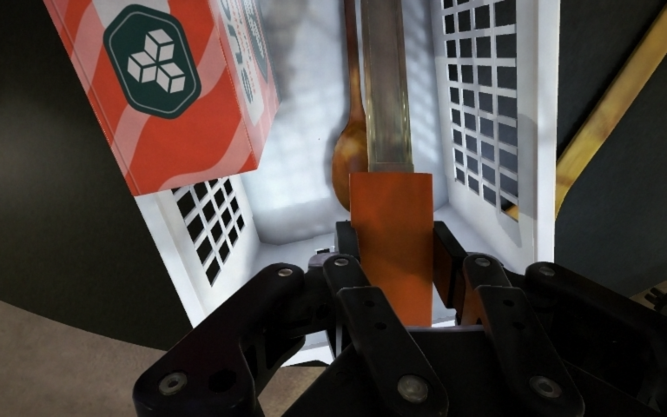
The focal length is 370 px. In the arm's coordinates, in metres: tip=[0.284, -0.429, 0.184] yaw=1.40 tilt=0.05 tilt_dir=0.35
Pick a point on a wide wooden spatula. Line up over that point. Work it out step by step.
Wide wooden spatula: pixel (623, 97)
Spot straight below the gripper: (358, 165)
Gap right in the image ≈ 0.189 m
Gap up in the image ≈ 0.050 m
Image right, in the arm's axes = (cos(yaw), sin(yaw)) = (cos(1.40), sin(1.40)) = (0.170, 0.985)
Image up, in the arm's axes = (-sin(yaw), cos(yaw)) = (-0.985, 0.170)
Move = gap right × image right + gap up × image up = 0.189 × (0.170, 0.985) + 0.050 × (-0.985, 0.170) = (-0.017, 0.195) m
Target = tip + move = (0.284, -0.429) + (-0.017, 0.195) = (0.267, -0.234) m
Distance to move = √((-0.017)² + 0.195²) = 0.196 m
Lined up already (within 0.02 m)? 0.196 ≥ 0.02, so no
